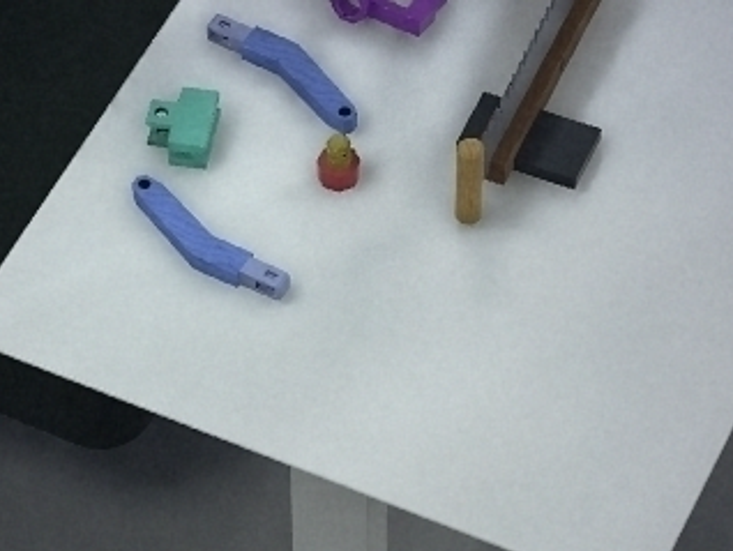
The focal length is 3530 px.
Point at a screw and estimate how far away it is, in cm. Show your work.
Location: (342, 169)
Endpoints: (316, 175), (356, 154)
Span in pixels = √((356 - 316)² + (175 - 154)²) = 45 px
Actual span ≈ 3.8 cm
Depth = focal length · actual span / span in pixels = 3530 · 3.8 / 45 = 298.1 cm
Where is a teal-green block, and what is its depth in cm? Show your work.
Location: (185, 118)
Endpoints: (176, 165), (187, 88)
Span in pixels = √((187 - 176)² + (165 - 88)²) = 78 px
Actual span ≈ 6.8 cm
Depth = focal length · actual span / span in pixels = 3530 · 6.8 / 78 = 307.7 cm
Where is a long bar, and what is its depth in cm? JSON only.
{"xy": [547, 146], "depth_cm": 293.4}
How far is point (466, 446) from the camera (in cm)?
277.1
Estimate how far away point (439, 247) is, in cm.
289.1
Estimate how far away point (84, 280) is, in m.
2.88
